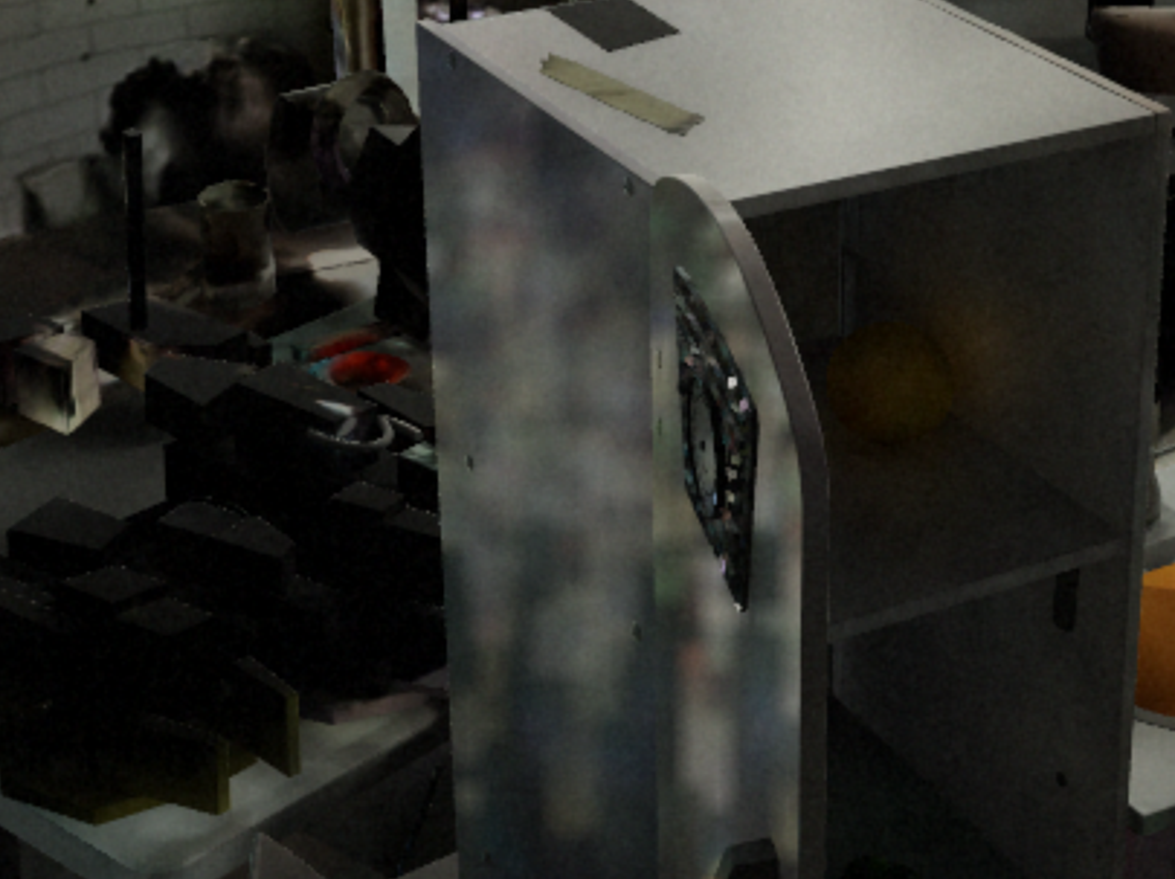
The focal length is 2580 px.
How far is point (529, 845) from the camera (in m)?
1.379
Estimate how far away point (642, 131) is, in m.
1.160
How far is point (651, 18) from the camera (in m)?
1.312
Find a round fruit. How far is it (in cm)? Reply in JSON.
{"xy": [897, 375], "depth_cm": 132.9}
